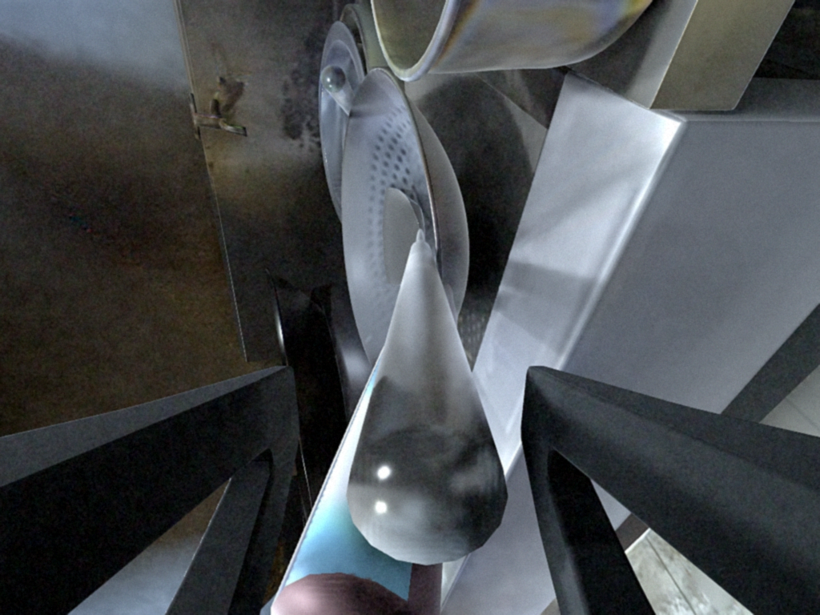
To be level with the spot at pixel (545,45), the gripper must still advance 0.115 metres.
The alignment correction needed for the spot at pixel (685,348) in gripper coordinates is 0.171 metres to the right and 0.084 metres down.
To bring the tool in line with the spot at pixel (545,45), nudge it right.
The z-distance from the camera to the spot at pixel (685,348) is 0.284 metres.
